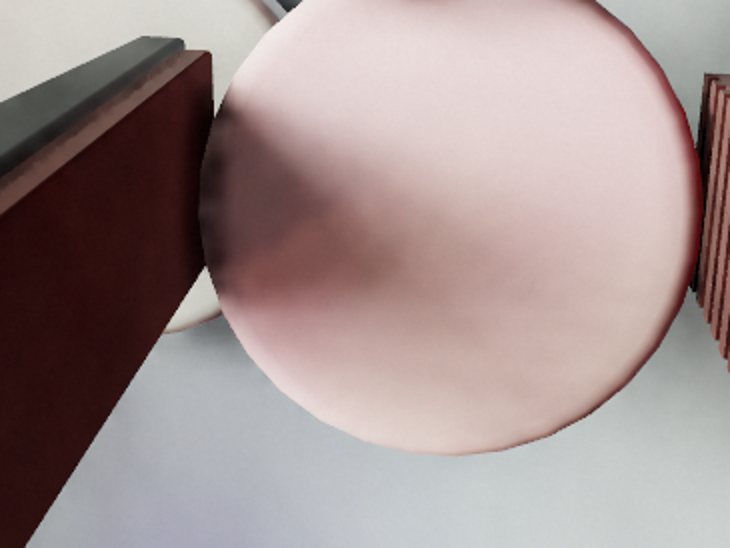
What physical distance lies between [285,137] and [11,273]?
0.047m

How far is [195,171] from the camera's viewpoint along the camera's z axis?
4.62 inches

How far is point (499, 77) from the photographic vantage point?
0.368 ft

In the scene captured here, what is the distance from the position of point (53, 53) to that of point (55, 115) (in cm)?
6.1

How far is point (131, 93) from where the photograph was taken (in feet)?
0.335

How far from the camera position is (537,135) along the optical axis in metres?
0.113

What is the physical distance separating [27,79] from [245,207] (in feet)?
0.151

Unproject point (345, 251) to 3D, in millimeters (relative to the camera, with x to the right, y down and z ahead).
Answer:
(-2, -2, 116)

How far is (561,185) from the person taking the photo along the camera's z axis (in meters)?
0.113

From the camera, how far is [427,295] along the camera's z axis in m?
0.116

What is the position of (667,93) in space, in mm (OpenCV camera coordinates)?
(29, -17, 112)

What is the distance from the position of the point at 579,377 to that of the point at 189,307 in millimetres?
55

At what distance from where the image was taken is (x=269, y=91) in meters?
0.114

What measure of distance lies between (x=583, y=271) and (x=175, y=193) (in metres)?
0.039

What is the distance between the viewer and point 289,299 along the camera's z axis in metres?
0.118

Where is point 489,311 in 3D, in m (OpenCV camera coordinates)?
(0.012, 0.004, 0.116)

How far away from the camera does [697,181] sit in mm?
113
